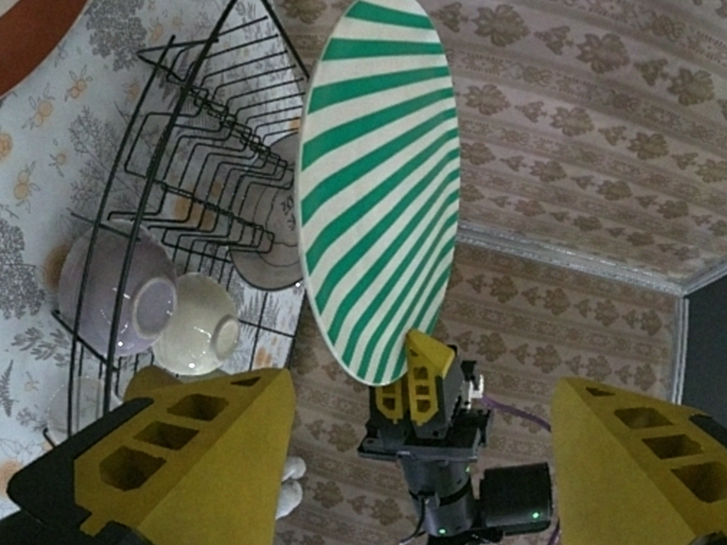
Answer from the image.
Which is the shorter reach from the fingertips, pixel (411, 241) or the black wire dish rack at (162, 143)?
pixel (411, 241)

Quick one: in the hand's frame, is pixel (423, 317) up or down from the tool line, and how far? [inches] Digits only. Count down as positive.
4

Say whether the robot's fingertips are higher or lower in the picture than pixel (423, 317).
lower

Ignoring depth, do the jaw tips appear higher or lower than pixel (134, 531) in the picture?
higher

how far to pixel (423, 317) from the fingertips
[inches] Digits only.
8

